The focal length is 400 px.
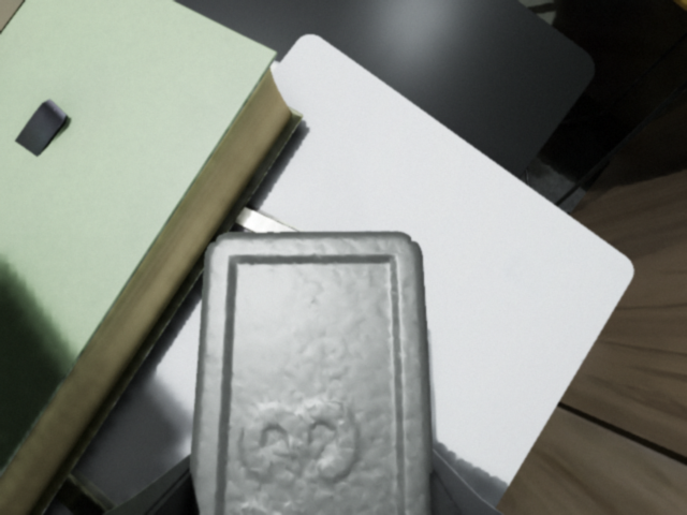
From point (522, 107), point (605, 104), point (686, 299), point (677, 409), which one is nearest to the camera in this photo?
point (522, 107)

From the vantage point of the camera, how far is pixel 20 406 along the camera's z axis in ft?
0.436

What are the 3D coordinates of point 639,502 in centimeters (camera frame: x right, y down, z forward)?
(32.0, 26.6, 43.5)

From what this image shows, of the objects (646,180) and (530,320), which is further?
(646,180)

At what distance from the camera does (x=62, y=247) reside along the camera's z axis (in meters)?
0.141

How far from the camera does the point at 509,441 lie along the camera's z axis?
184mm

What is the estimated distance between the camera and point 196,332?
17.8 centimetres

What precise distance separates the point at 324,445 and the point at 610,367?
2.270ft

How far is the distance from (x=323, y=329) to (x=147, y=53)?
0.436 feet

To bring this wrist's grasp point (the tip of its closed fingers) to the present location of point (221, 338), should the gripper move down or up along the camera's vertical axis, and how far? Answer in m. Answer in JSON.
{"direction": "up", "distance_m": 0.033}

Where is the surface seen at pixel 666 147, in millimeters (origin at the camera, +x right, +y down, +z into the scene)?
(809, -276, 1007)

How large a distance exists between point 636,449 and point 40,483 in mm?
591

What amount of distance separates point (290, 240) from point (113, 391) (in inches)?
5.03

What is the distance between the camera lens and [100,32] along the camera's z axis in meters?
0.156

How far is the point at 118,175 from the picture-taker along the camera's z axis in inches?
5.67

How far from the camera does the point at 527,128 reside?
25.8 centimetres

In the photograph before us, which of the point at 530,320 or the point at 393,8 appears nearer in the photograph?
the point at 530,320

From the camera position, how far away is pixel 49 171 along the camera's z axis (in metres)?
0.147

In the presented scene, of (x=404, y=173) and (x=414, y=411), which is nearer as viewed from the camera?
(x=414, y=411)

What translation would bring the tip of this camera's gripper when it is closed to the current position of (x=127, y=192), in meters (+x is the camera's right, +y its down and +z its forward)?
(-0.071, -0.074, 0.045)

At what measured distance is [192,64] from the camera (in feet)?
0.488

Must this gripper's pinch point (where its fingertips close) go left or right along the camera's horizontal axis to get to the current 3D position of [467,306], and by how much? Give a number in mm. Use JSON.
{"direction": "right", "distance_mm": 64}

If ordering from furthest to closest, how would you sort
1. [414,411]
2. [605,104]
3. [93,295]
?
[605,104]
[93,295]
[414,411]

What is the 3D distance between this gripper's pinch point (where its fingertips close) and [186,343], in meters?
0.103

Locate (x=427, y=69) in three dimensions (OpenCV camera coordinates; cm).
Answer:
(5.4, -12.2, 25.9)

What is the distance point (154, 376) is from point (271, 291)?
117 millimetres
